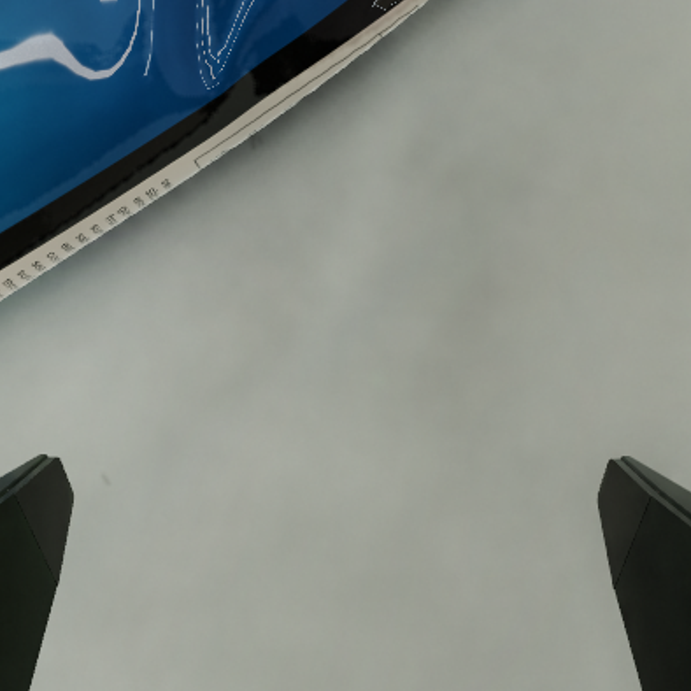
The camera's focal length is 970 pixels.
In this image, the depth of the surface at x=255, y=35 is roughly 7.4 inches.
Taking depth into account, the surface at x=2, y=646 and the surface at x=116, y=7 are 4.6 inches apart.
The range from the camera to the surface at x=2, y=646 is 4.8 inches.
